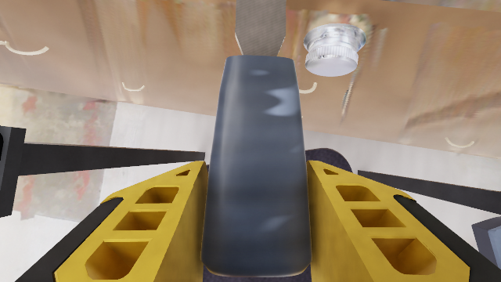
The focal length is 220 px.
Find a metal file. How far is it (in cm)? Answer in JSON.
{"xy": [251, 95], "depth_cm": 8.0}
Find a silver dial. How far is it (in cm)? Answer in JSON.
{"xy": [337, 43], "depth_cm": 24.7}
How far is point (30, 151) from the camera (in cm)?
28.7
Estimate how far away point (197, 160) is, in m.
1.001
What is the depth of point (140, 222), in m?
0.064
